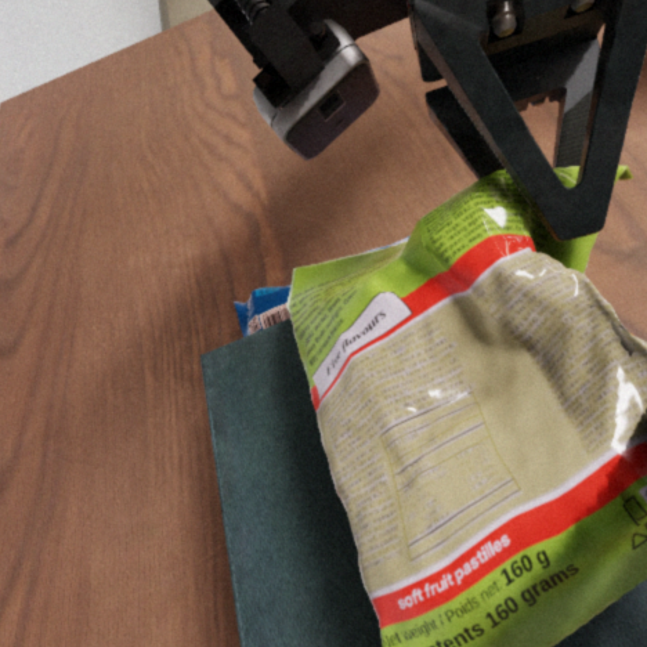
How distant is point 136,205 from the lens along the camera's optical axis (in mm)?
580

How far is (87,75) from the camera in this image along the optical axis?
0.840 m

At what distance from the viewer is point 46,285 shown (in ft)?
1.775

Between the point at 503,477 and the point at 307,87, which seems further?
the point at 307,87

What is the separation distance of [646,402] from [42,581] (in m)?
0.356

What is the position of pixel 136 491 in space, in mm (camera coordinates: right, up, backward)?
(-122, -111, -361)

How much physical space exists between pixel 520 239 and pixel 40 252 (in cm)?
53.9

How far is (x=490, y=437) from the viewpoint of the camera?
162 mm

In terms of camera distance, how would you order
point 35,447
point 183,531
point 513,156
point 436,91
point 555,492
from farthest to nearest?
point 35,447 → point 183,531 → point 436,91 → point 513,156 → point 555,492

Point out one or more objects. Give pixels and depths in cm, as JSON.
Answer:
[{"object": "green snack bag", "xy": [479, 473], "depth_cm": 15.5}]

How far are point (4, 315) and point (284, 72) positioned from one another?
45.4 cm

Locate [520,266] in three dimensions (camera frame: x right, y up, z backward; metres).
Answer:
(0.059, 0.017, -0.164)

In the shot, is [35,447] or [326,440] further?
[35,447]

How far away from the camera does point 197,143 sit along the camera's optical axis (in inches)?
24.43

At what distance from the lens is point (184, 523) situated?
335 mm

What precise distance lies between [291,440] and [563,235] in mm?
147

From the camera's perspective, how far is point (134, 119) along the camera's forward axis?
0.703 m

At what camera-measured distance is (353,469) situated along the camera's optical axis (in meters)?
0.177
